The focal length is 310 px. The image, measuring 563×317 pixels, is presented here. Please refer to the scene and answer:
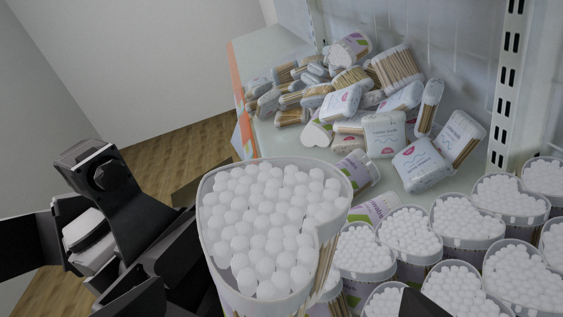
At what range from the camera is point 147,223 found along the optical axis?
19.5 centimetres

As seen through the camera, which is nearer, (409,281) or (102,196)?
(102,196)

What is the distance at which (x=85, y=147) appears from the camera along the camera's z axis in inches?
6.81

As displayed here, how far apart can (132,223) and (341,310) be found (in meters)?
0.198

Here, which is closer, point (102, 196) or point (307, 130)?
point (102, 196)

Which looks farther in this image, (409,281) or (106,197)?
(409,281)

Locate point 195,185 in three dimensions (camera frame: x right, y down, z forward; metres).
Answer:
(-0.481, 0.149, 1.712)

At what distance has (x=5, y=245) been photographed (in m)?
0.441

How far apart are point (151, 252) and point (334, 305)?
16.8 centimetres

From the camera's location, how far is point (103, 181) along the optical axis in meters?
0.162

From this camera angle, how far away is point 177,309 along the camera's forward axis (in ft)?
0.465

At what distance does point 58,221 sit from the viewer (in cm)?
38.4

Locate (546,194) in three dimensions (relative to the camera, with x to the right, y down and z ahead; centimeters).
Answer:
(23.5, 3.2, 27.1)

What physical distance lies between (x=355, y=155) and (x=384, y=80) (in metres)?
0.162

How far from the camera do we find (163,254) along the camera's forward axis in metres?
0.173

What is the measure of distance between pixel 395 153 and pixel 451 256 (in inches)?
9.21

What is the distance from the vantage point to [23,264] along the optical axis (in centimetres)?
45.8
